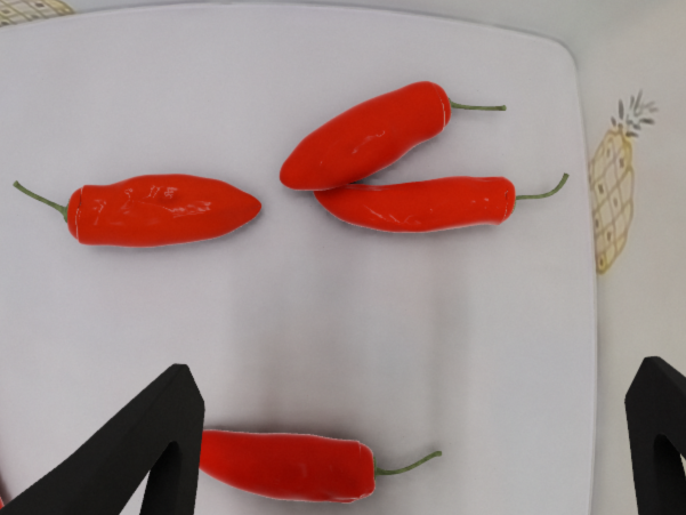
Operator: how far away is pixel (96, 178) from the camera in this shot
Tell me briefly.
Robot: 33.3 centimetres, roughly.
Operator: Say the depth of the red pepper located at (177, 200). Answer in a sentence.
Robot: It's 29.4 centimetres away.
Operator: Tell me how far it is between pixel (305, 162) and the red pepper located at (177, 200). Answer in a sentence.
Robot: The distance is about 8.1 centimetres.
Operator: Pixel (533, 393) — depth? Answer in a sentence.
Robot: The depth is 31.7 centimetres.
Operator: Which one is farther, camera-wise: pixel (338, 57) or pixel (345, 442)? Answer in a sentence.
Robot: Pixel (338, 57) sits farther back.
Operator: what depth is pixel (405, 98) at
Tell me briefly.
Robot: Roughly 31.7 centimetres from the viewpoint.
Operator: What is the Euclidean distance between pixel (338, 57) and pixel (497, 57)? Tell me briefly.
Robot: roughly 12.7 centimetres
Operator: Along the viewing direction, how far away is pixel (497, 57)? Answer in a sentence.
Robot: The depth is 37.5 centimetres.
